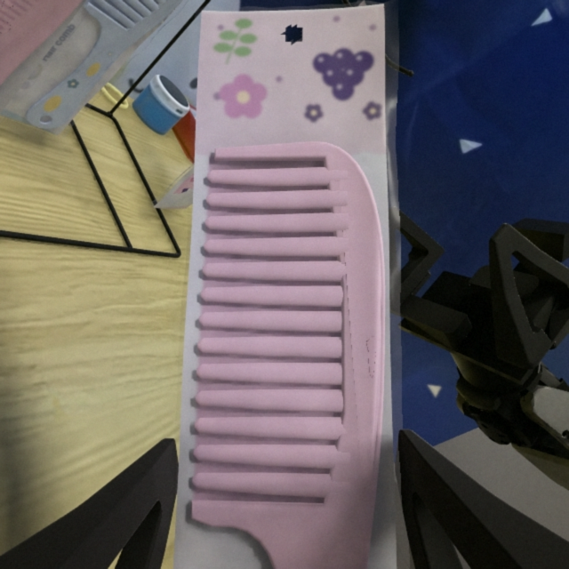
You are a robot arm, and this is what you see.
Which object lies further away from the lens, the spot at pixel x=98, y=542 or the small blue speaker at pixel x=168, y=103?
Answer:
the small blue speaker at pixel x=168, y=103
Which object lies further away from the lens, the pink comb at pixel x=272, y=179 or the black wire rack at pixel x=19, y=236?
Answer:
the black wire rack
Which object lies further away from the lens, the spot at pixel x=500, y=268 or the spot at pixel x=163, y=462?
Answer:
the spot at pixel x=500, y=268
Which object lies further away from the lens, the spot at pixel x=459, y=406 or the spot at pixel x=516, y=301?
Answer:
the spot at pixel x=459, y=406
